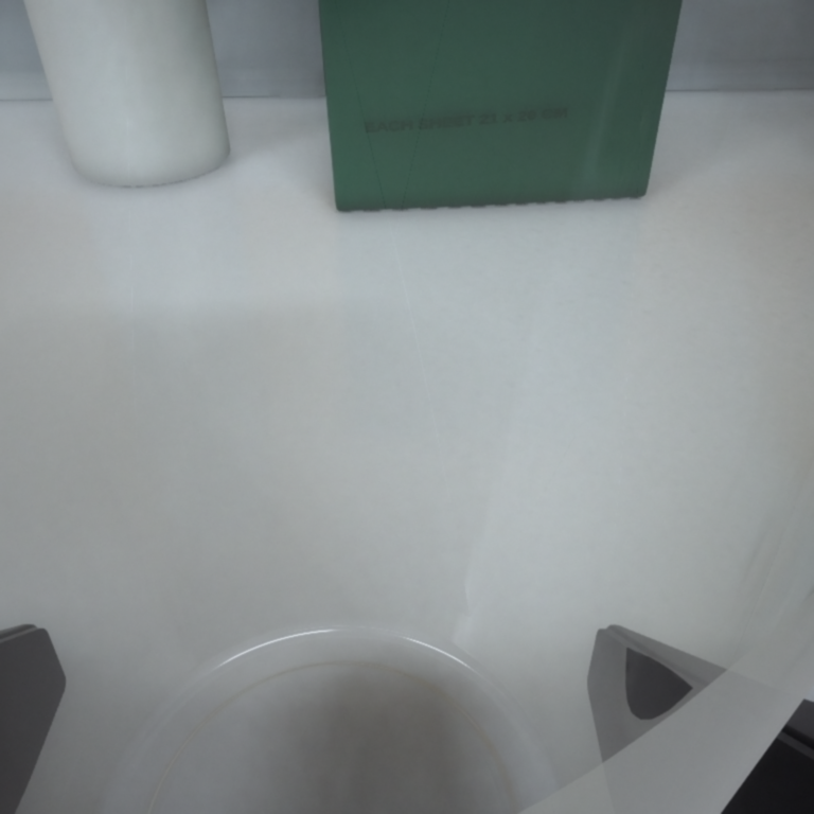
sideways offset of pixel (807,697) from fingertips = Right: 8.2 centimeters
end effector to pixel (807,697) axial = 2.2 centimeters
